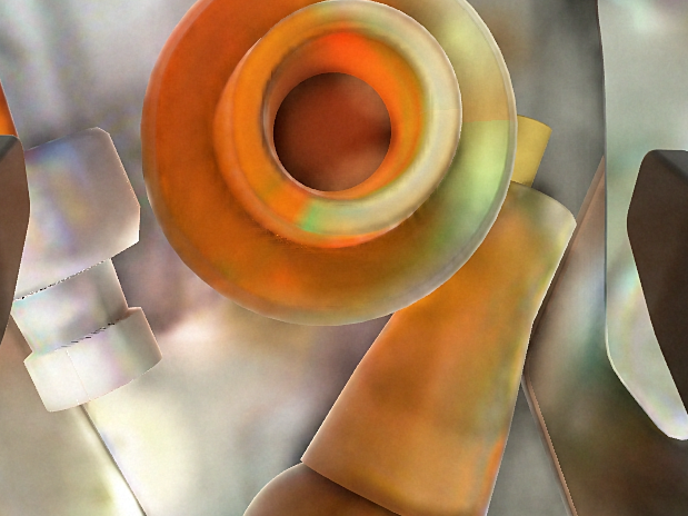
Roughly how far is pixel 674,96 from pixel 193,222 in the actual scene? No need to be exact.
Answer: Approximately 11 cm
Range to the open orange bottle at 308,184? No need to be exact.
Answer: Approximately 10 cm
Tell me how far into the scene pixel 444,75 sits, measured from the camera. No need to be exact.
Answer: Approximately 9 cm
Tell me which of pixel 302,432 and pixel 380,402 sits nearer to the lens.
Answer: Pixel 380,402
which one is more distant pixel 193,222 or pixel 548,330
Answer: Pixel 548,330
